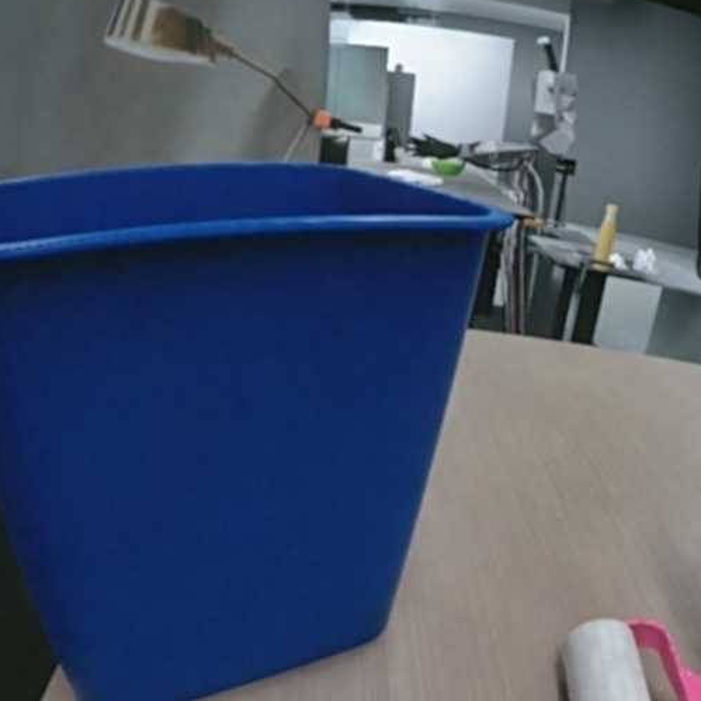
<question>What depth does the camera see the blue plastic bin located at [217, 544] at?</question>
<answer>About 9.9 inches</answer>
<question>which of the point at [482, 496] and the point at [148, 531] does the camera see from farther away</question>
<answer>The point at [482, 496]</answer>
<question>what is distance of the point at [200, 542] to the camera</question>
<answer>About 9.7 inches</answer>
<question>What's the straight distance from the point at [679, 364] over to the blue plastic bin located at [217, 544]?</question>
<answer>About 32.1 inches</answer>
<question>Could you estimate how far the point at [385, 305] is from the camera?</question>
<answer>About 9.5 inches</answer>
